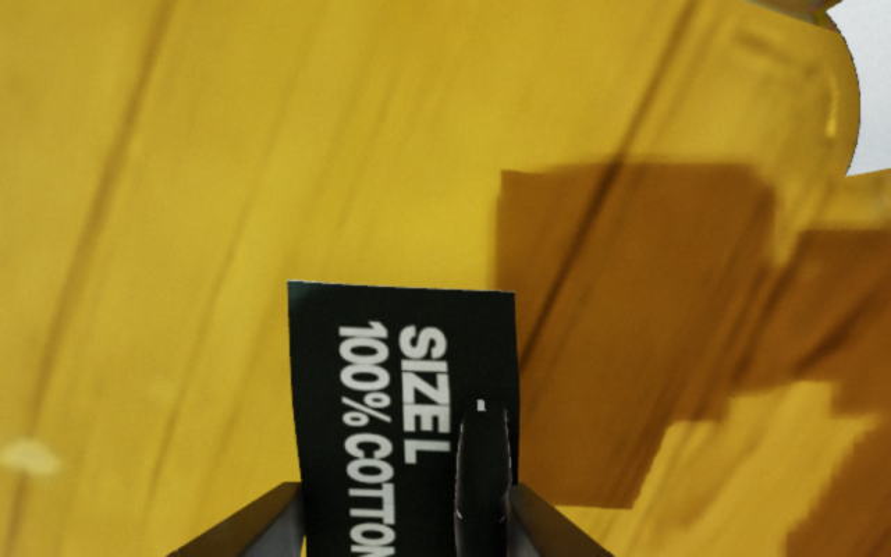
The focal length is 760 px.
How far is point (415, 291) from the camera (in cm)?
13.7
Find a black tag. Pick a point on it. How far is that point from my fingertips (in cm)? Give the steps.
Where the fingertips would meet: pixel (413, 496), depth ≈ 15.2 cm
Black tag: pixel (446, 391), depth ≈ 14.1 cm
Ahead = object depth - fingertip depth = 14.1 - 15.2 = -1.1 cm
Right of the fingertips ≈ 0.7 cm
Down from the fingertips ≈ -2.3 cm
Straight-line distance = √(ahead² + right² + down²) = √((-1.1)² + 0.7² + (-2.3)²) = 2.6 cm
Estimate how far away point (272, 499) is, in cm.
13.9
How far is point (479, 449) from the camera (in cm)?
13.4
